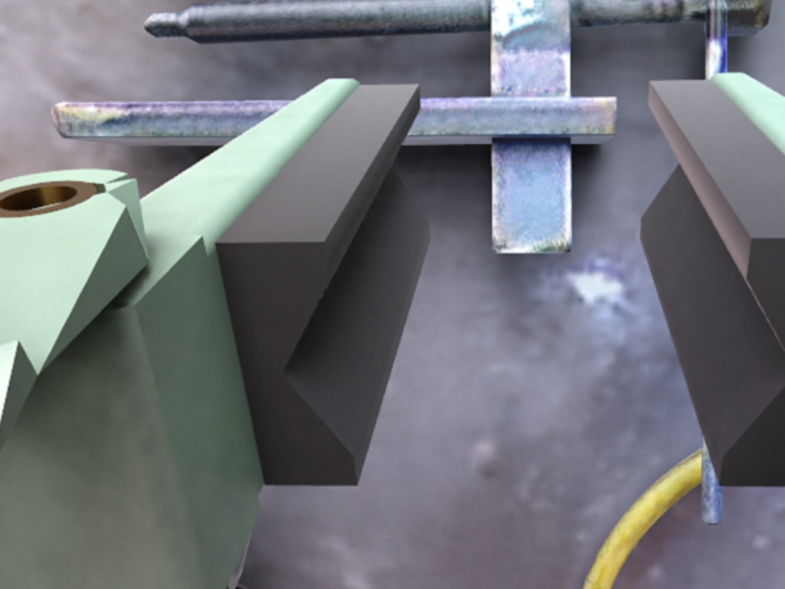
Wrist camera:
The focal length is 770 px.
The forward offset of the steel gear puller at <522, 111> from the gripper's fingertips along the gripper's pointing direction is 5 centimetres.
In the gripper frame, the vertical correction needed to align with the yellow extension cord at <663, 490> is 9 centimetres down.
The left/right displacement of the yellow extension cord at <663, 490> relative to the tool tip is 3 centimetres to the right.
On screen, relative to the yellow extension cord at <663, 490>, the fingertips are higher.
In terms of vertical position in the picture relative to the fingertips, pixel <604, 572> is further down.
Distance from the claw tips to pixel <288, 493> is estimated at 12 centimetres.
